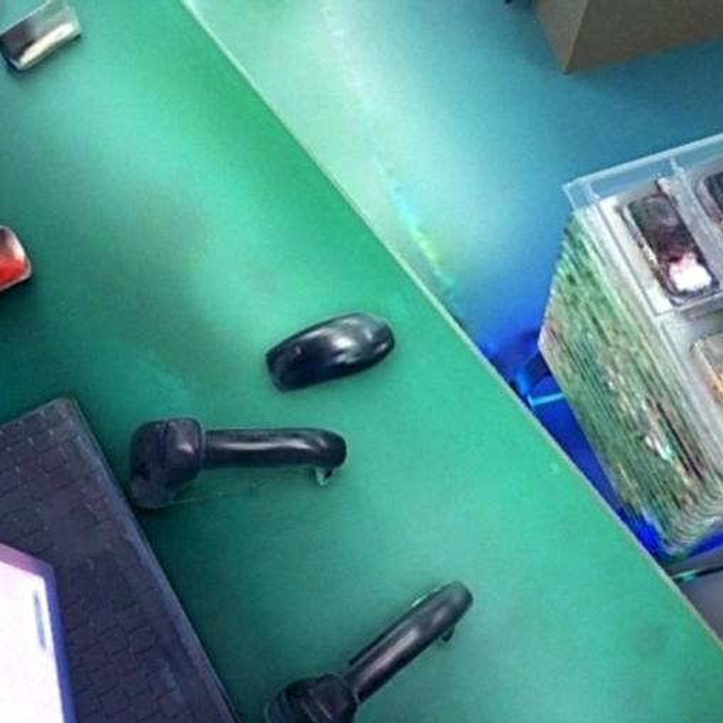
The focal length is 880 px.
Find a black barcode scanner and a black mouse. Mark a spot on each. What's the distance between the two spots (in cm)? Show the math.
Black barcode scanner: pixel (182, 441), depth ≈ 67.6 cm
Black mouse: pixel (331, 354), depth ≈ 75.3 cm
Gap across the image ≈ 13.8 cm
Depth gap = 75.3 - 67.6 = 7.7 cm
Straight-line distance = √(gap across the image² + depth gap²) = √(13.8² + 7.7²) = 15.8 cm
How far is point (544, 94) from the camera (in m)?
1.784
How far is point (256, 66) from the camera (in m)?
1.838
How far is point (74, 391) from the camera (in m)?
0.787
